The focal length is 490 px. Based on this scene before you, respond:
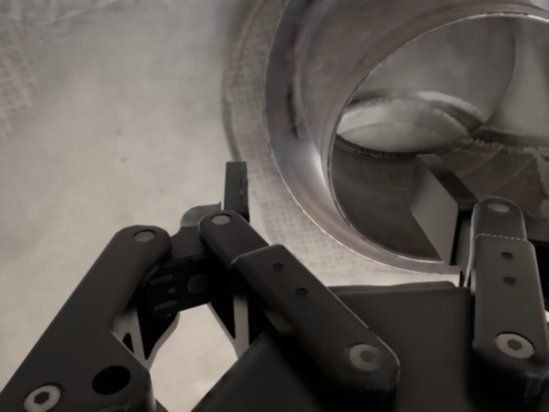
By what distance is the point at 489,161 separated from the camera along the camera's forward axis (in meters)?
0.288

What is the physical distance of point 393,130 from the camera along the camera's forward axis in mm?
310

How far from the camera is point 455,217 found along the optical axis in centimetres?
13.8

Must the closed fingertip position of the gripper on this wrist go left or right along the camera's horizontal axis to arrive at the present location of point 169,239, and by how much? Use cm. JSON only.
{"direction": "left", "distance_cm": 4.5}

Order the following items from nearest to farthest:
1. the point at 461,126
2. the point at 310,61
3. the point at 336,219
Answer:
the point at 310,61 < the point at 461,126 < the point at 336,219

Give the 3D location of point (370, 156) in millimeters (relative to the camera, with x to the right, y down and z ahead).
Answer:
(64, -33, 332)

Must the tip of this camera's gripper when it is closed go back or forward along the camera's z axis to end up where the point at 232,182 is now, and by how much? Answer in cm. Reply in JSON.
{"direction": "back", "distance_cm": 2.7}

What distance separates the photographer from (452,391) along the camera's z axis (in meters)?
0.079

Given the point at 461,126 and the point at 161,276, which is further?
the point at 461,126

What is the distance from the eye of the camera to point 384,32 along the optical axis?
193mm

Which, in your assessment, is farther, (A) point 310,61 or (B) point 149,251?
(A) point 310,61

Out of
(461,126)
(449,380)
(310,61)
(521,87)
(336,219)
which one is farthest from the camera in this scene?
(336,219)

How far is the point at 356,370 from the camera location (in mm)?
75

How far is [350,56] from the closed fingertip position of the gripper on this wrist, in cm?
6.3

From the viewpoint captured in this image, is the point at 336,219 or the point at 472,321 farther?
the point at 336,219

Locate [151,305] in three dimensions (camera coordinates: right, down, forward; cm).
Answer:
(-3.0, 2.4, 11.9)

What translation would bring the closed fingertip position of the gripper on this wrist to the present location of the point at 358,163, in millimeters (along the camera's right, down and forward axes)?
(35, -18, 143)

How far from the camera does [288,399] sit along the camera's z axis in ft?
0.256

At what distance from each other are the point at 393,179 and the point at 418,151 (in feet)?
0.114

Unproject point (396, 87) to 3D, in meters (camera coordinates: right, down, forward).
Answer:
(0.072, -0.070, 0.289)

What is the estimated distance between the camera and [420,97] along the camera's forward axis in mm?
294

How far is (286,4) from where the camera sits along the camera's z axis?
0.862 feet

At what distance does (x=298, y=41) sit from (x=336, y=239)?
132 mm

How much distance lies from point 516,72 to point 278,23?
14.3 centimetres

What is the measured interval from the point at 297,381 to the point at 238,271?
0.029 metres

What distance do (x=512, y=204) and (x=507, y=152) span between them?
16.8 cm

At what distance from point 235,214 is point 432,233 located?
0.068m
